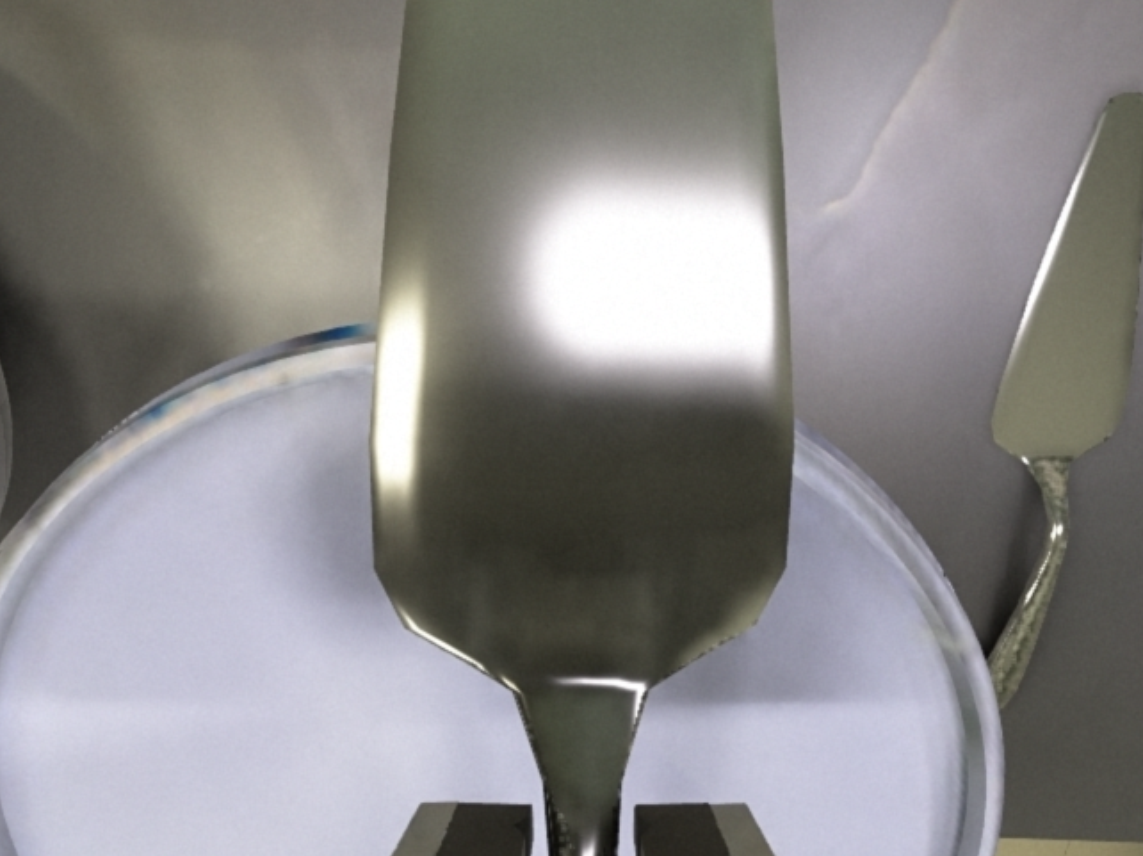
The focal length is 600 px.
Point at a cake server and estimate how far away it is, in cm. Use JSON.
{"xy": [640, 121], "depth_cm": 6.1}
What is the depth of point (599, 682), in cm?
7.8
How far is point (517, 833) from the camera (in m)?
0.070
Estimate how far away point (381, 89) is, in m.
0.209
